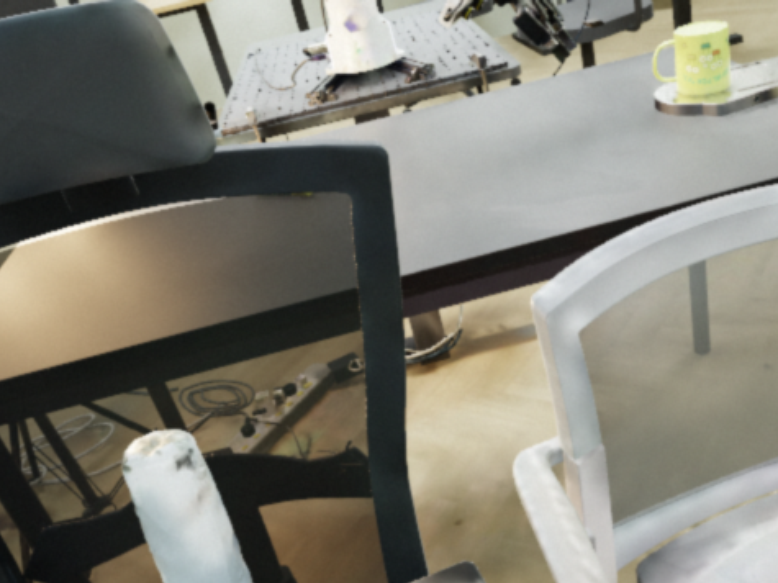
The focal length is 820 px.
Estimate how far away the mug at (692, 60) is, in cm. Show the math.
Physical size ≈ 11.7 cm
Endpoints: (692, 22), (692, 94)
Size in pixels = 94 − 22 = 72 px
Distance = focal length × physical size / size in pixels = 820 × 11.7 / 72 = 133.2 cm
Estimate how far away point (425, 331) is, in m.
2.119
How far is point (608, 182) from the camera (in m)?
1.130
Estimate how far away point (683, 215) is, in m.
0.840
